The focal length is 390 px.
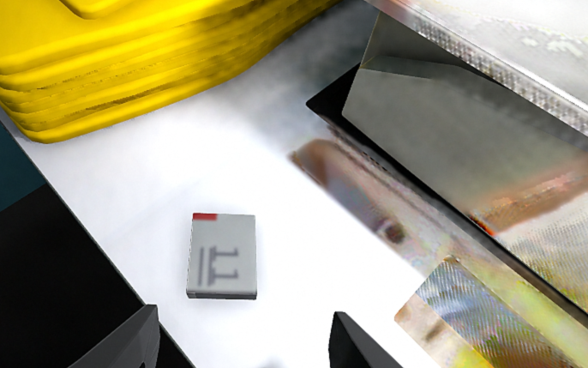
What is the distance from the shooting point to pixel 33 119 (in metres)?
0.16

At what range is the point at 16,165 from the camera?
819mm

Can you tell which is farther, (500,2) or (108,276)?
(108,276)

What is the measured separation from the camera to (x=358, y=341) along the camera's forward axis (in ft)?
0.29

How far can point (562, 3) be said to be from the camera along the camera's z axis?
10.8 cm

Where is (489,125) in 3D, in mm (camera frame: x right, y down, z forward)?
(65, -20, 141)

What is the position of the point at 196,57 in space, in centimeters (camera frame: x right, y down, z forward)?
(-4.6, -5.8, 17.7)

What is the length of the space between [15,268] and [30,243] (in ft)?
0.21

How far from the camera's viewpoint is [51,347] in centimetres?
73.7

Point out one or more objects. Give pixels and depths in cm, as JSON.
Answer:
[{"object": "small grey block", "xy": [212, 256], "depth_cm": 14.5}]

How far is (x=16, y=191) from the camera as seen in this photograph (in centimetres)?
86.6

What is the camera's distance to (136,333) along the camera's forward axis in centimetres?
8.2

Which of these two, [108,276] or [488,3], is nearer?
[488,3]

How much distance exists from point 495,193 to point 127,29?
6.14 inches

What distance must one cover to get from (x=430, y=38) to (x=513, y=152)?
0.198 ft

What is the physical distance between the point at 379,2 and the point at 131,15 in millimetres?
103

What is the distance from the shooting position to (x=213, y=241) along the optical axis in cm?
14.8

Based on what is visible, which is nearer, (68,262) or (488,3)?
(488,3)
